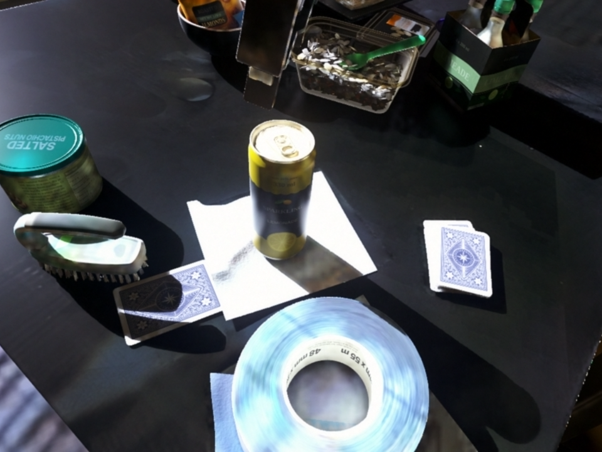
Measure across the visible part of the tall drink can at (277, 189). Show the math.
Real size ≈ 5.5 cm
Opposite edges: (250, 189), (311, 189)
Size in the image = 311 − 250 = 61 px
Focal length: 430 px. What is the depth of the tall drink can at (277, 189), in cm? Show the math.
Distance from the camera = focal length × real size / size in the image = 430 × 5.5 / 61 = 38.8 cm
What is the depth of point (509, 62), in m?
0.662
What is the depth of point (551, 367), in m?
0.431
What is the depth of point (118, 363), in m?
0.363
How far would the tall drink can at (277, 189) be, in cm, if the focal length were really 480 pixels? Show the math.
Distance from the camera = focal length × real size / size in the image = 480 × 5.5 / 61 = 43.3 cm
